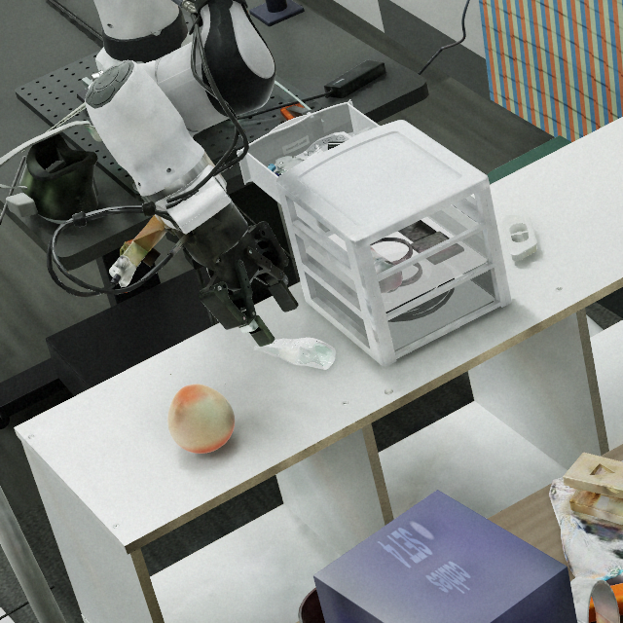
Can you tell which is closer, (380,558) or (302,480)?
(380,558)

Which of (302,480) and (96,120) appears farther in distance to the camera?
(302,480)

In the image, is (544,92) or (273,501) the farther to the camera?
(544,92)

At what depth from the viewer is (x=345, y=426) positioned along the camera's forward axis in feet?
8.08

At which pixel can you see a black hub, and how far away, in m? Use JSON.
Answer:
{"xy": [359, 78], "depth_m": 3.204}

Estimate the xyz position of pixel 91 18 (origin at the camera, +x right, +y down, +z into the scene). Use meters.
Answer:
(-0.356, -0.475, 3.604)

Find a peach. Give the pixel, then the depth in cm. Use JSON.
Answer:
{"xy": [204, 431], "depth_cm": 243.8}

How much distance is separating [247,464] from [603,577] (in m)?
0.42

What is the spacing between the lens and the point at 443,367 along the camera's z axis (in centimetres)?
251.7

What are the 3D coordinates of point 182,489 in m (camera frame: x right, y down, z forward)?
(-0.141, 0.195, 2.432)

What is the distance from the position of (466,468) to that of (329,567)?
0.86 m

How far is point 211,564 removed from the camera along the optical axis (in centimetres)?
279.0

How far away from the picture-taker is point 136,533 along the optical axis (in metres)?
2.38

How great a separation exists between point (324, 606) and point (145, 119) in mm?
660

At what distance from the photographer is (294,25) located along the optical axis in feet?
11.24

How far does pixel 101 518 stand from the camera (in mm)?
2419

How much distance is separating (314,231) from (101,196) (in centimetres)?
60.8

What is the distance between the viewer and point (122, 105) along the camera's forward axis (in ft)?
7.93

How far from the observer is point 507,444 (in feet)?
9.41
